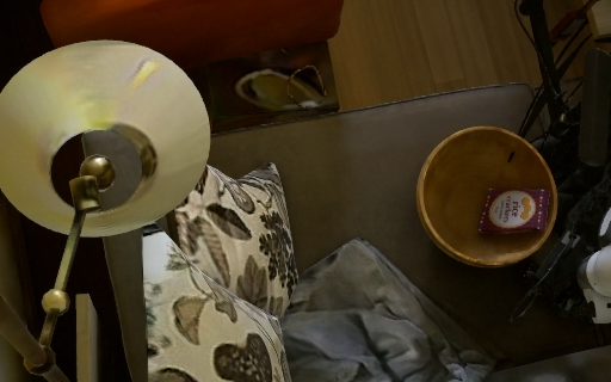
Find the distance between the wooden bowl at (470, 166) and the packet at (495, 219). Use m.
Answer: 0.13 meters
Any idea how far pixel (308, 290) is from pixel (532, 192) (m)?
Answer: 0.49 meters
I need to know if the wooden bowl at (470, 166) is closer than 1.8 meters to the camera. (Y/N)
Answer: N
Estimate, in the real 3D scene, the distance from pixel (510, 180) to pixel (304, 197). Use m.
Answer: 0.42 meters
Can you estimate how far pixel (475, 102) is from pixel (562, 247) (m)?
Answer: 0.41 meters
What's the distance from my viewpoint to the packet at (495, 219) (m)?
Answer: 2.23 meters
